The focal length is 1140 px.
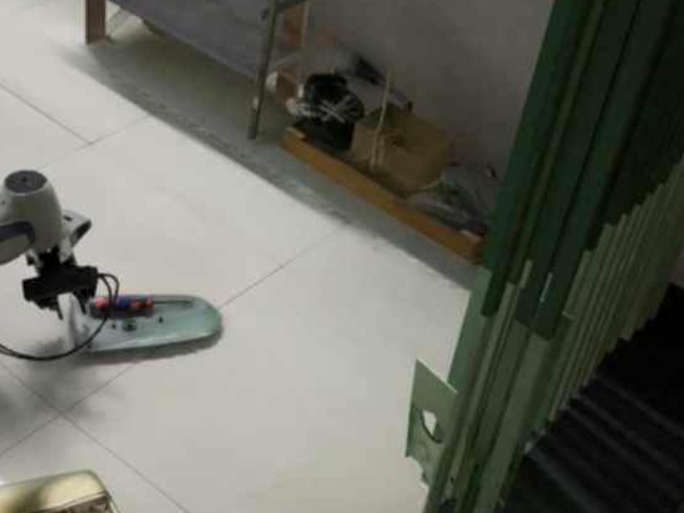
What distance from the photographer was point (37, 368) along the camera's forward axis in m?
2.164

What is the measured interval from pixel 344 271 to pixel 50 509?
3.567 ft

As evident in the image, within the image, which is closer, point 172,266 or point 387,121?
point 172,266

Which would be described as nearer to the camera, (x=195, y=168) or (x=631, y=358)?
(x=631, y=358)

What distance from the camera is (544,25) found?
2524 millimetres

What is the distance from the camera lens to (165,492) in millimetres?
1987

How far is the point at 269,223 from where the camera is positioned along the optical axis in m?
2.590

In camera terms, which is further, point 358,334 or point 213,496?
point 358,334

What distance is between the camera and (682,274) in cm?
260.3

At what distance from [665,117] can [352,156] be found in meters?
1.068

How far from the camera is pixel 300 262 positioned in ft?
8.208

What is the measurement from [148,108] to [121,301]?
2.465 ft

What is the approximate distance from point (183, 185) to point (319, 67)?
565 millimetres

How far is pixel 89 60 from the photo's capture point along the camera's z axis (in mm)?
3004

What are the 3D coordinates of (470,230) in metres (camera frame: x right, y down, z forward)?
(0.291, -0.060, 2.588)

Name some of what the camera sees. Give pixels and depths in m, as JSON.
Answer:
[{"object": "grey cover", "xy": [126, 324], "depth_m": 2.270}]

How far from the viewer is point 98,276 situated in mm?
2053

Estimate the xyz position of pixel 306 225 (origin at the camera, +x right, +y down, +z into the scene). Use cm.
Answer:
(-8.0, -7.2, 260.5)
